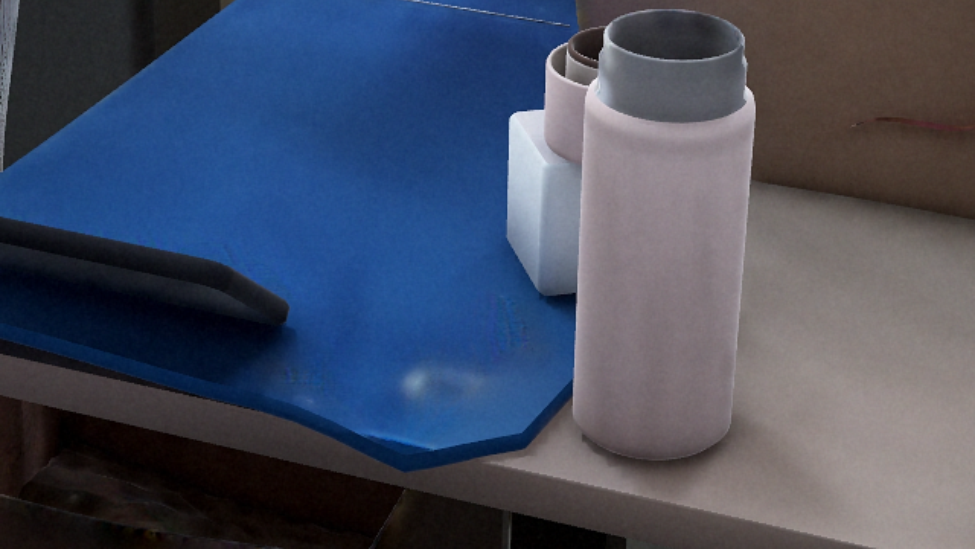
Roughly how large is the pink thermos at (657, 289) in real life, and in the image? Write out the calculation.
Real span ≈ 16.9 cm
Edge pixels: (646, 458), (676, 9)
Span in pixels = √((676 - 646)² + (458 - 9)²) = 450 px
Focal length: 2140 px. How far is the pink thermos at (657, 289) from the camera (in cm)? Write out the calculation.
Depth = focal length × real span / span in pixels = 2140 × 16.9 / 450 = 80.4 cm
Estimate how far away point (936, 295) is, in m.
0.94
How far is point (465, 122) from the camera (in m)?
1.07
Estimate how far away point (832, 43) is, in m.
0.99
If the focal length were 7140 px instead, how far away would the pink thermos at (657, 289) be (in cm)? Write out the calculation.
Depth = focal length × real span / span in pixels = 7140 × 16.9 / 450 = 268.1 cm
